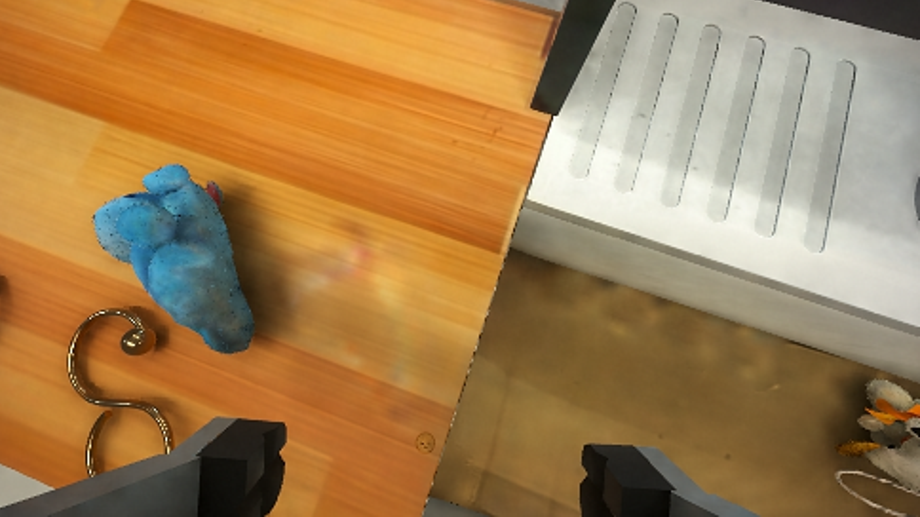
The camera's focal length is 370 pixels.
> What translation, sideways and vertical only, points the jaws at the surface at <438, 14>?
0.1 cm to the right; 15.2 cm up.
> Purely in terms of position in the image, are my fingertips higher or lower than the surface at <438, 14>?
Lower.
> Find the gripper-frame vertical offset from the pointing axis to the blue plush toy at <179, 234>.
5.2 cm up.
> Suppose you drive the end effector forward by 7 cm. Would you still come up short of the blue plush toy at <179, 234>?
No.
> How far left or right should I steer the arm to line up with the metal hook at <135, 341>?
10.9 cm to the left.
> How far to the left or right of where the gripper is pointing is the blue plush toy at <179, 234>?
8.1 cm to the left.
